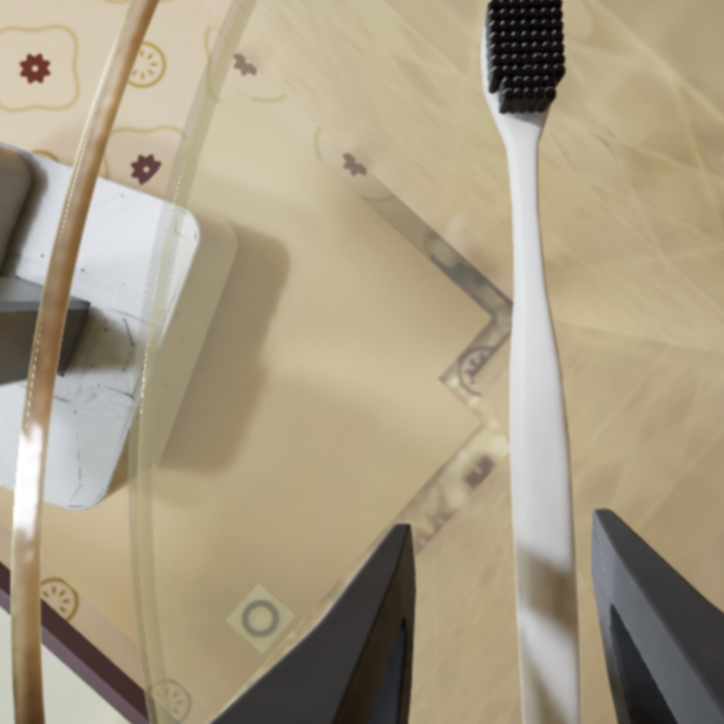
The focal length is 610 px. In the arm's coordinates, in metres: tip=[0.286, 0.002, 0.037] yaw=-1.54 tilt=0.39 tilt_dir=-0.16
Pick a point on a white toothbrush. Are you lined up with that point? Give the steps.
White toothbrush: pixel (527, 61)
Where the gripper would land: (489, 505)
Gap right in the image ≈ 0.009 m
Gap up in the image ≈ 0.090 m
Image right, in the arm's axes = (cos(yaw), sin(yaw)) = (cos(-1.54), sin(-1.54)) = (0.031, -1.000)
Image up, in the arm's axes = (-sin(yaw), cos(yaw)) = (1.000, 0.031)
Move = gap right · image right + gap up · image up = 0.009 · (0.031, -1.000) + 0.090 · (1.000, 0.031) = (0.090, -0.006) m
Target = tip + move = (0.286, 0.002) + (0.090, -0.006) = (0.376, -0.004) m
Length of the move = √(0.090² + (-0.006)²) = 0.090 m
Lined up (within 0.02 m)? 0.090 ≥ 0.02, so no
